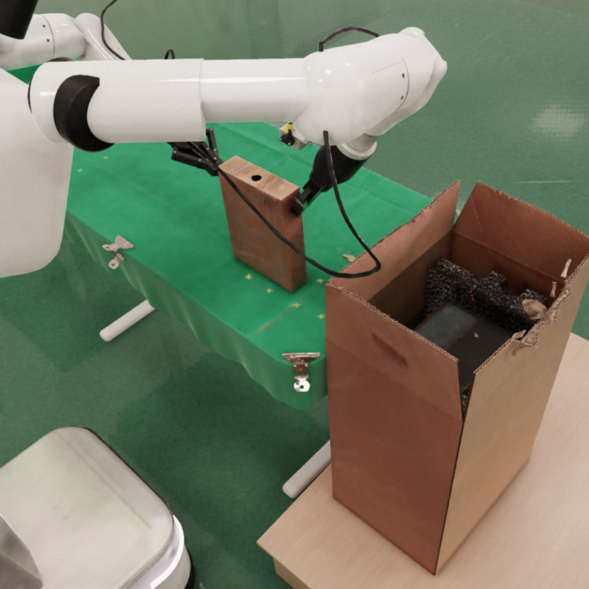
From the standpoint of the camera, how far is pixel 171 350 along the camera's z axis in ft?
7.682

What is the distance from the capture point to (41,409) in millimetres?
2199

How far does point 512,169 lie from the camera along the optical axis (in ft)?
9.676

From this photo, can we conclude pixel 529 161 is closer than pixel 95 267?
No

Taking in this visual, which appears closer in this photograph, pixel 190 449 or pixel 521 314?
pixel 521 314

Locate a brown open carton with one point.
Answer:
(395, 373)

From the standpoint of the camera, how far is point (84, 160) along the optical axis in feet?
6.113

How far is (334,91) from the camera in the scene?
0.769 meters

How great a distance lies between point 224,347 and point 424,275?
464 mm

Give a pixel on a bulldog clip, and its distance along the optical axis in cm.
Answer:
[300, 368], 130.3 cm

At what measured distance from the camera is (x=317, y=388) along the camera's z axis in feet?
4.566

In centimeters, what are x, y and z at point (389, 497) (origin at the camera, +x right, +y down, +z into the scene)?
(20.5, 43.8, 147.8)

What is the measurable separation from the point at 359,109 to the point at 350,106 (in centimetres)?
1.4

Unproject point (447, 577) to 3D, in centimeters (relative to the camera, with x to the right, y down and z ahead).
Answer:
(34.5, 63.7, 154.6)

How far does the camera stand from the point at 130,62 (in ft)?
2.609

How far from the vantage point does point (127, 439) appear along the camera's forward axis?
209.6 centimetres

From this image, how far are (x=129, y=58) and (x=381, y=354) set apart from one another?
0.814 metres

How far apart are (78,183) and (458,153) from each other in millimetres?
1846

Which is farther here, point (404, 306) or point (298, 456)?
point (298, 456)
